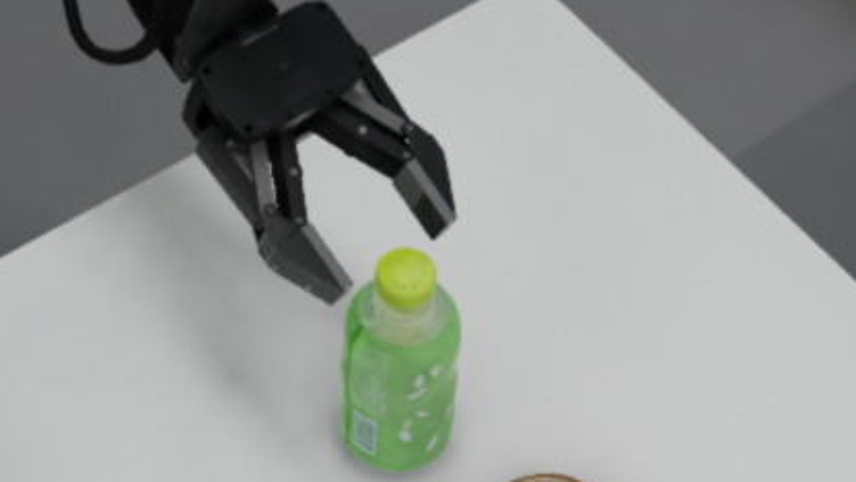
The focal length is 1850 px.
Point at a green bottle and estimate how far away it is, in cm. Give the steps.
Position in the image: (377, 400)
Endpoints: (339, 370), (456, 380)
Apparent size = sqrt((456 - 339)^2 + (380 - 370)^2) = 117 px
Actual size ≈ 6.2 cm
Distance from the camera = focal length * actual size / apparent size = 1850 * 6.2 / 117 = 98.0 cm
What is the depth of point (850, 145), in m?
2.209
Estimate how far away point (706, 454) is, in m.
1.047
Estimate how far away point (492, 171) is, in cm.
114.5
